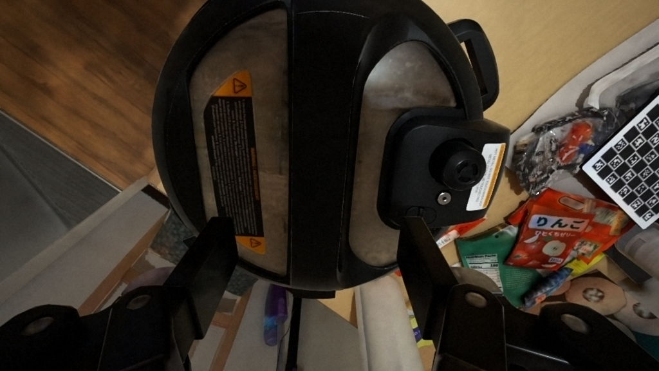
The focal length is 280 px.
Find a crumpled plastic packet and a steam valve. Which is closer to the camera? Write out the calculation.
Crumpled plastic packet: at (580, 141), depth: about 44.8 cm
Steam valve: at (455, 160), depth: about 17.5 cm
Comparison: 17.5 < 44.8
Closer: steam valve
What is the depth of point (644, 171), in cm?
46.1
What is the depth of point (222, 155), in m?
0.202
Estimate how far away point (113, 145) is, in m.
1.315
